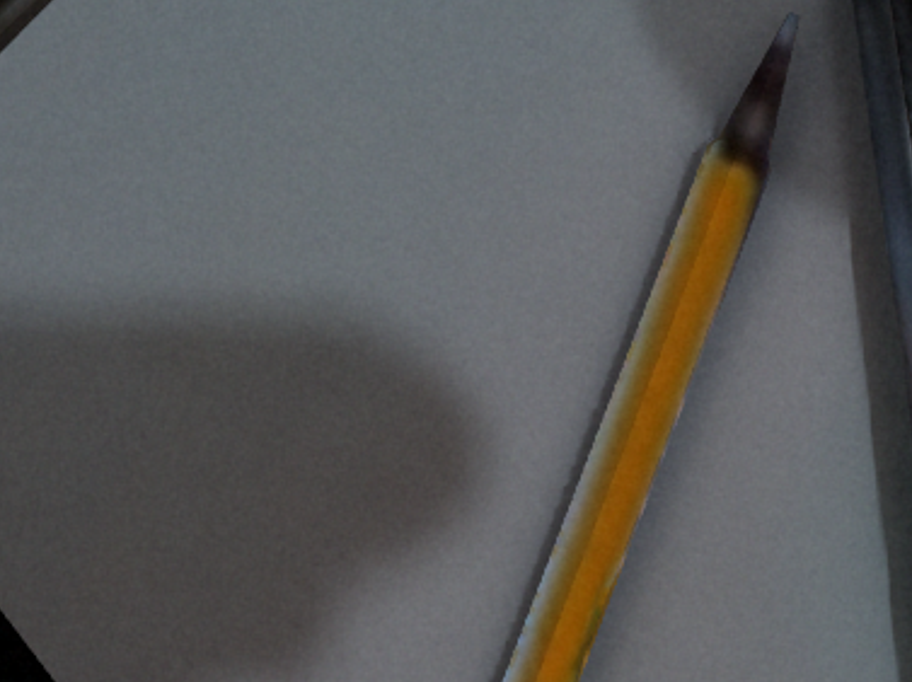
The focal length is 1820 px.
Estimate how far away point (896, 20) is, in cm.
27.7
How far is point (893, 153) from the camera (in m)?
0.265
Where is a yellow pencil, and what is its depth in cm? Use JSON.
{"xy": [717, 209], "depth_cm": 27.3}
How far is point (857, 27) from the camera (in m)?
0.272
